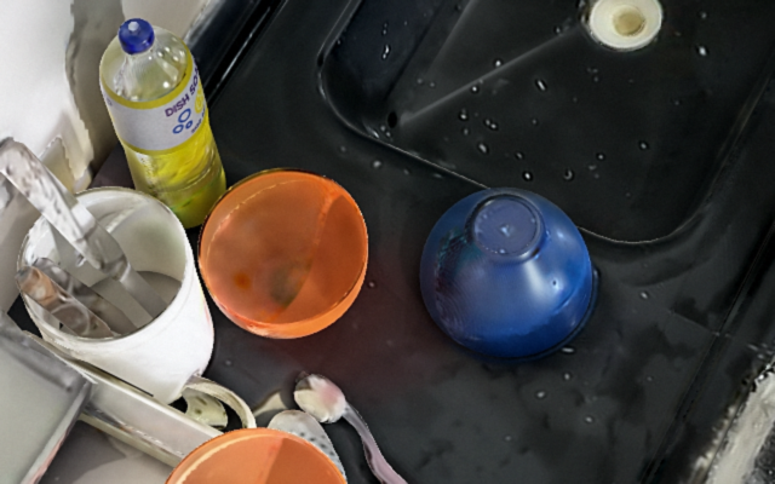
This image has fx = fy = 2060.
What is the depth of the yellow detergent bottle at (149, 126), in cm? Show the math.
Physical size ~ 6.4 cm
Opposite edges: (117, 137), (207, 108)
Apparent size = sqrt((207 - 117)**2 + (137 - 108)**2) = 95 px
Distance from the camera = focal length * physical size / apparent size = 2060 * 6.4 / 95 = 138.8 cm
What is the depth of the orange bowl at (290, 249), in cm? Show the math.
Physical size ~ 11.8 cm
Opposite edges: (197, 252), (367, 252)
Apparent size = 367 - 197 = 170 px
Distance from the camera = focal length * physical size / apparent size = 2060 * 11.8 / 170 = 143.0 cm
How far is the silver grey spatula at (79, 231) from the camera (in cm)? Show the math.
Physical size ~ 2.3 cm
Opposite edges: (69, 241), (94, 217)
Apparent size = sqrt((94 - 69)**2 + (241 - 217)**2) = 35 px
Distance from the camera = focal length * physical size / apparent size = 2060 * 2.3 / 35 = 135.4 cm
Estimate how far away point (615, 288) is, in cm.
145.6
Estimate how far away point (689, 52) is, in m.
1.67
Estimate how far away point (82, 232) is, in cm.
136.9
